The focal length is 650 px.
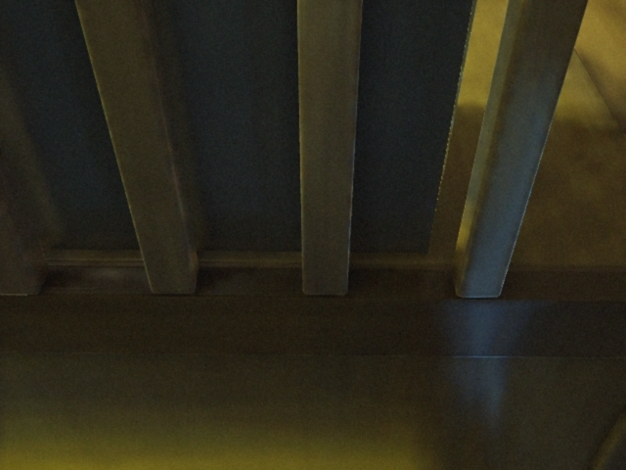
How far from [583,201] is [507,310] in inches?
2.44

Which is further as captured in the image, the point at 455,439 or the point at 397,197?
the point at 455,439

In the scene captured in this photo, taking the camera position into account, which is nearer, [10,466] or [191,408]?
[191,408]

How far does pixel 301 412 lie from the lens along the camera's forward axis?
264 millimetres

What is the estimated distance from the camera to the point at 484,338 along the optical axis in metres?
0.225

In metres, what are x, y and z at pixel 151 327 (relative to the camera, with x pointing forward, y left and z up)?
(0.222, 0.055, -0.031)

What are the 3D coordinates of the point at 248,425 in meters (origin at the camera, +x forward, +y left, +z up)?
(0.272, 0.027, -0.079)

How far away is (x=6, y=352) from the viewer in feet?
0.778

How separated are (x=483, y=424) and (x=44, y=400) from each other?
17.8 centimetres

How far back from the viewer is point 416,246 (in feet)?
0.730

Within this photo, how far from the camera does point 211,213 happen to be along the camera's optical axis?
213mm

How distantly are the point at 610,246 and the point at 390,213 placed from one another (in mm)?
81

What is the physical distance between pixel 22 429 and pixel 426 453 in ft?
0.569

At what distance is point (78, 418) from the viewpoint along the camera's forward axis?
26.9 cm

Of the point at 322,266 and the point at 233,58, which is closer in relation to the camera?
the point at 233,58

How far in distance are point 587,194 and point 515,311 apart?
0.065 metres

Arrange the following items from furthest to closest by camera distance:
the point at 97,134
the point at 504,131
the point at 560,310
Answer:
the point at 560,310 → the point at 97,134 → the point at 504,131

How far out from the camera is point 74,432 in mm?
276

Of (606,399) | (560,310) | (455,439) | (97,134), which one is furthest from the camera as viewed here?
(455,439)

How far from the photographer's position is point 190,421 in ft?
0.885

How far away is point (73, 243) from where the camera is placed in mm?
223

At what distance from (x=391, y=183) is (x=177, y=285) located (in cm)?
7.5

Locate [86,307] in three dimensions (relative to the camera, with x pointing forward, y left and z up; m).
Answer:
(0.215, 0.074, -0.024)
